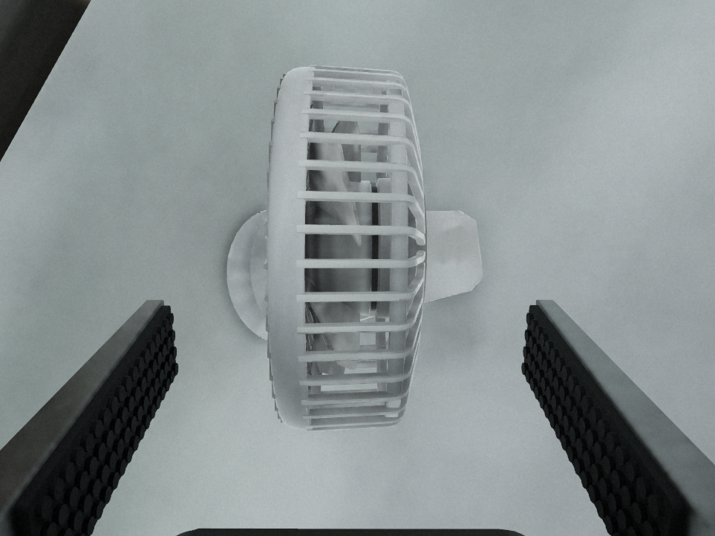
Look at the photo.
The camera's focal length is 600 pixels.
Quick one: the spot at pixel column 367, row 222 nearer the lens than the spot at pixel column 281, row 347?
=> No
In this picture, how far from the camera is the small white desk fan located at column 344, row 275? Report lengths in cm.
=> 20.8 centimeters
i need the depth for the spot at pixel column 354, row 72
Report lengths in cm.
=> 19.7 centimeters
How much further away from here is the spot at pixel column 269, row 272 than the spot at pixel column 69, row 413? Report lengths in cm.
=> 5.8 centimeters
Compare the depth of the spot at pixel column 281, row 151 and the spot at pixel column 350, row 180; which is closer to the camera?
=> The spot at pixel column 281, row 151
